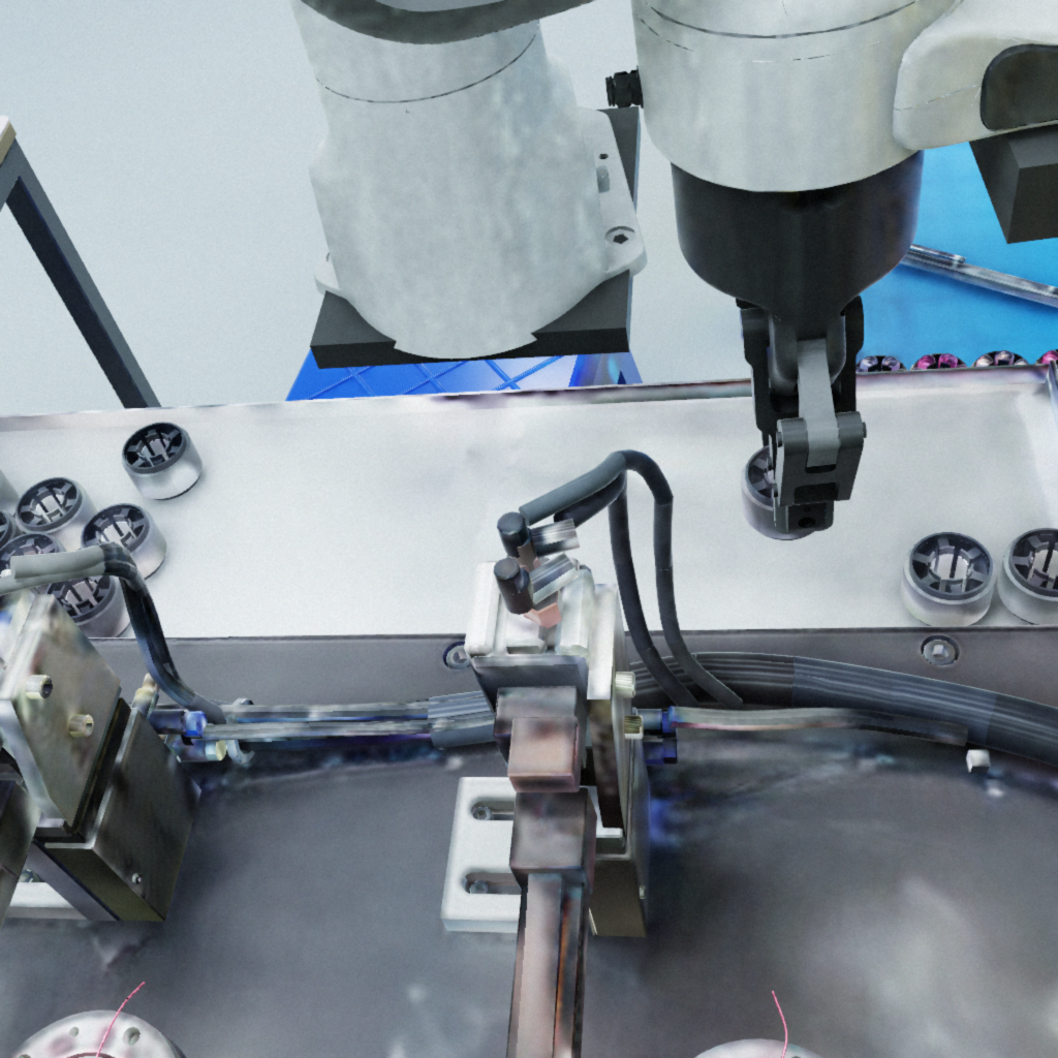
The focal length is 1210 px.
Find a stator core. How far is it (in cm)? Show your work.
Pixel: (161, 445)
Edge pixels: (142, 427), (182, 494)
Span in the image = sqrt((182 - 142)^2 + (494 - 427)^2) = 78 px
Real span: about 4.0 cm
Depth = focal length * real span / span in the image = 1210 * 4.0 / 78 = 62.1 cm
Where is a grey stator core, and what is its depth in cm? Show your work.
Pixel: (934, 564)
Edge pixels: (902, 579), (995, 579)
Span in the image = 995 - 902 = 93 px
Real span: about 3.6 cm
Depth = focal length * real span / span in the image = 1210 * 3.6 / 93 = 46.8 cm
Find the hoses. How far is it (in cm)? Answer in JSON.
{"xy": [595, 479], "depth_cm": 33.7}
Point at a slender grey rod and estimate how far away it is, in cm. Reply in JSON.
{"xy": [1030, 289], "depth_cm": 77.1}
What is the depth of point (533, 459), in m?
0.595
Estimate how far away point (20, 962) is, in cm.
45.3
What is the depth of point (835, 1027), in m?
0.394
